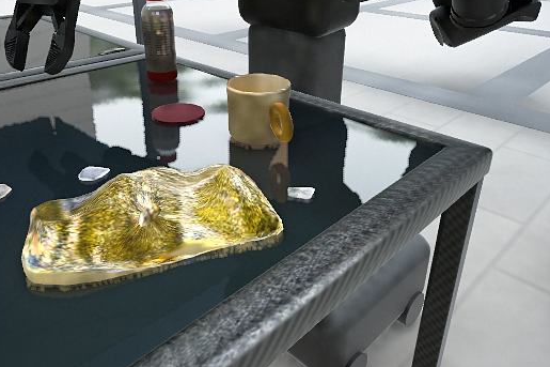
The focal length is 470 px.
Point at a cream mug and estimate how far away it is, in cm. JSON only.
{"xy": [261, 123], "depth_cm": 64.3}
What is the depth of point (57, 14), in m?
0.753
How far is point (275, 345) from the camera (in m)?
0.364
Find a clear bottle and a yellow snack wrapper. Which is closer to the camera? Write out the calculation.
Clear bottle: pixel (156, 33), depth ≈ 88.5 cm
Yellow snack wrapper: pixel (112, 215), depth ≈ 47.2 cm
Depths: 47.2 < 88.5
Closer: yellow snack wrapper
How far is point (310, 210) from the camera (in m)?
0.513
